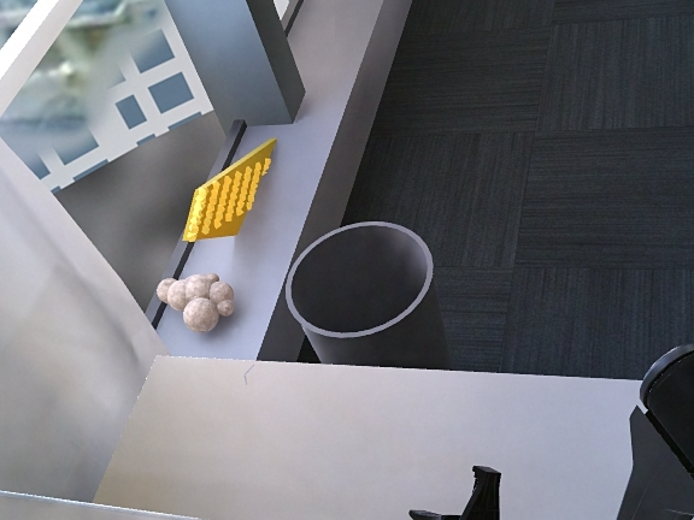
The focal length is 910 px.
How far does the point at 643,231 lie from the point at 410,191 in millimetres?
633

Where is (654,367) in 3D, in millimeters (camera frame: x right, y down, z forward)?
(198, 69, 585)

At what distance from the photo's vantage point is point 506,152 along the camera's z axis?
2511mm

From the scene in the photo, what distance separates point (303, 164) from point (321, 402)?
4.263 ft

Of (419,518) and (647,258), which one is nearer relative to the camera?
(419,518)

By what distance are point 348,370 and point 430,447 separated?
0.544 feet

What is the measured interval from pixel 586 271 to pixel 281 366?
3.767 feet

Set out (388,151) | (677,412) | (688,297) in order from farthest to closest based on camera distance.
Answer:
(388,151) > (688,297) > (677,412)

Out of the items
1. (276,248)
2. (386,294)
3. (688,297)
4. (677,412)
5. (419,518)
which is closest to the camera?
(677,412)

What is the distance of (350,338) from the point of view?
1.540 m

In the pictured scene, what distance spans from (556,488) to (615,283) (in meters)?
1.188

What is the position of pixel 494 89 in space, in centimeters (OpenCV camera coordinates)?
(43.9, -50.7, 270.5)

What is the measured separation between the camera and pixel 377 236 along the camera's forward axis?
1.713 m

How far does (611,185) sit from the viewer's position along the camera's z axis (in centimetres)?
232.9

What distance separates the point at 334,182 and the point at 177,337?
628 millimetres

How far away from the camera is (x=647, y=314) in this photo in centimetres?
204.0

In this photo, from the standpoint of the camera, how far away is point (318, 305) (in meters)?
1.757

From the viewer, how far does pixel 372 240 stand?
1.722 meters

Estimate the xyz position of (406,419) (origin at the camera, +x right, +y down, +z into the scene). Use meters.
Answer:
(0.074, 0.197, 1.126)

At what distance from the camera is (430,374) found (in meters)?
1.161

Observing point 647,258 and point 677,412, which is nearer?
point 677,412

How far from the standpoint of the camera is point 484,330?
6.970ft

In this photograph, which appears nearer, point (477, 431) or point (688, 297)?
point (477, 431)
